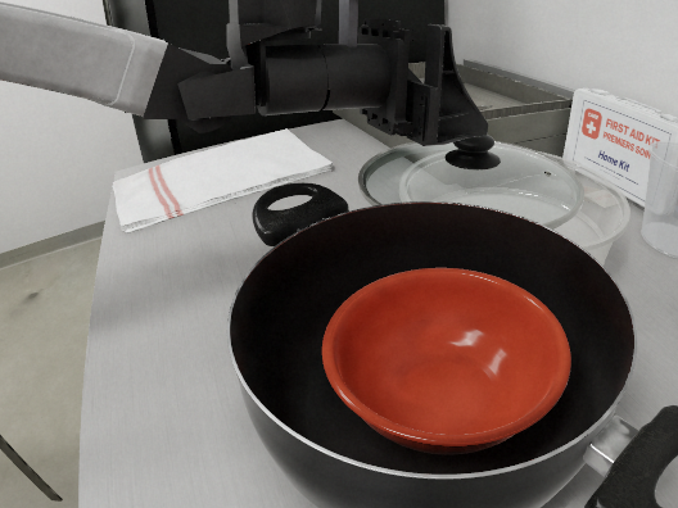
Seen from the camera, which is farther off, the folded white towel at (143, 211) or the red bowl at (487, 354)?
The folded white towel.
What's the distance to point (57, 407) from the camera position?
Roughly 148.0 cm.
Which is closer to the camera if you compare point (455, 240) and point (289, 27)?
Point (289, 27).
how far away is point (591, 84) from the camera in this shot
Roughly 68.4 cm.
Looking at this photo, what's the depth of point (290, 411)?
Roughly 32.6 cm.
For this image, determine the depth of point (578, 12).
Roughly 65.1 cm.
Calculate the distance from the red bowl at (487, 354) to the folded white towel at (143, 211).
Roughly 51.7 cm.
How far away does point (536, 313) sit from the point where this was shot?
Roughly 31.5 cm.
